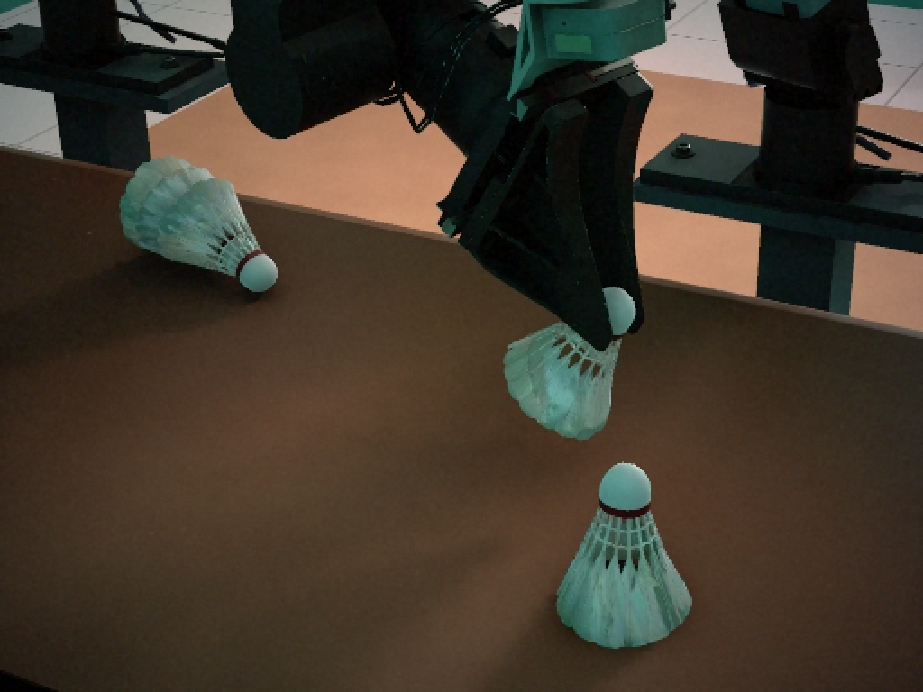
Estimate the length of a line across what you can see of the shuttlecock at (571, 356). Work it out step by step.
Physical size ~ 5.3 cm
Edges: (515, 342), (614, 368)
Size in the image = sqrt((614 - 515)**2 + (368 - 342)**2) = 102 px
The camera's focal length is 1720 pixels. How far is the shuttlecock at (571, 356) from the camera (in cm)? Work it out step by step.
Depth = focal length * physical size / size in the image = 1720 * 5.3 / 102 = 89.4 cm
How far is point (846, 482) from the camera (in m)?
0.866
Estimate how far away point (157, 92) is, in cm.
135.0
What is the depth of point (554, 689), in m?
0.729
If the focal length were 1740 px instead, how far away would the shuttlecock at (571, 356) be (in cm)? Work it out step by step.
Depth = focal length * physical size / size in the image = 1740 * 5.3 / 102 = 90.4 cm
